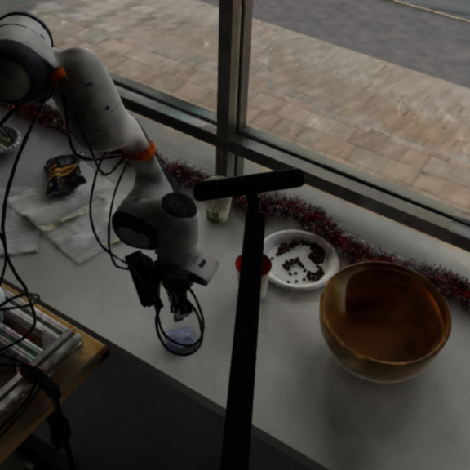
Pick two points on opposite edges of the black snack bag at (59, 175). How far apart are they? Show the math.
Real size ≈ 10.2 cm
Opposite edges: (46, 179), (80, 170)
Apparent size = √((80 − 46)² + (179 − 170)²) = 35 px
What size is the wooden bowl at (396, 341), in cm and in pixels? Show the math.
Real size ≈ 29.3 cm
Opposite edges: (326, 283), (436, 357)
Apparent size = √((436 − 326)² + (357 − 283)²) = 133 px
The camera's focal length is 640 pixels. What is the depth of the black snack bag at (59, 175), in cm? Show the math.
Depth = focal length × real size / apparent size = 640 × 10.2 / 35 = 186.5 cm
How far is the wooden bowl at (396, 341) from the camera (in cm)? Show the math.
Depth = focal length × real size / apparent size = 640 × 29.3 / 133 = 141.0 cm
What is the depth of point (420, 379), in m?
1.463
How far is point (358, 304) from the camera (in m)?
1.566
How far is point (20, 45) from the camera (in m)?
1.002
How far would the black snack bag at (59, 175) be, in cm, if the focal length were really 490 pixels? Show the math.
Depth = focal length × real size / apparent size = 490 × 10.2 / 35 = 142.8 cm
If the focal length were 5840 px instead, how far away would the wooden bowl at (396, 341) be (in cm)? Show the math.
Depth = focal length × real size / apparent size = 5840 × 29.3 / 133 = 1286.6 cm
